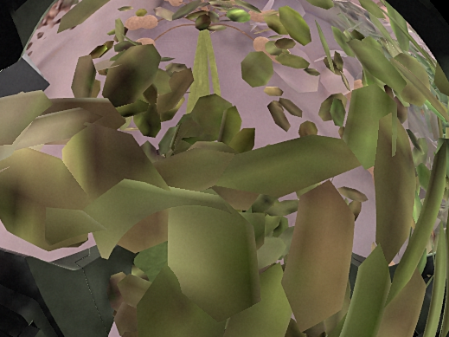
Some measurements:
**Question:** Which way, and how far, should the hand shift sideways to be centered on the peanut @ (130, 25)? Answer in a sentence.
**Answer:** Measured left/right from the fingertips, the peanut @ (130, 25) sits 7.8 centimeters left.

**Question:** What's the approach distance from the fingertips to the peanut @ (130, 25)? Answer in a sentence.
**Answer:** Ignoring sideways offset, the peanut @ (130, 25) is ahead of the fingertips along the gripper's pointing direction by 8.0 centimeters.

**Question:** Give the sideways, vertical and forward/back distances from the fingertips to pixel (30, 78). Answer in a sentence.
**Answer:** The end effector reaches pixel (30, 78) with its fingertips after moving 16.9 centimeters left, 12.3 centimeters up and 4.9 centimeters forward.

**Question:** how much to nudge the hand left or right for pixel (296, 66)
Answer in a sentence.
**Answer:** Laterally, pixel (296, 66) lies away from the gripper tips by 4.8 centimeters right.

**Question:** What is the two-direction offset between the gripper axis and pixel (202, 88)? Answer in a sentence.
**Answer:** You point straight at pixel (202, 88) after moving 1.1 centimeters left and 8.6 centimeters up.

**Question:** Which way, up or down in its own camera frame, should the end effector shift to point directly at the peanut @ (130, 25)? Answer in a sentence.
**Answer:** To be aimed dead at the peanut @ (130, 25), I should move in my camera view up.

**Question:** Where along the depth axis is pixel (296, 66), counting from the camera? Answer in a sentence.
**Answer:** Seen from the camera, pixel (296, 66) lies at a depth of 10.3 centimeters.

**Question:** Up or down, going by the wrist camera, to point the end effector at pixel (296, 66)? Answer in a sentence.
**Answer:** For the jaws to point directly at pixel (296, 66), the camera frame direction is up.

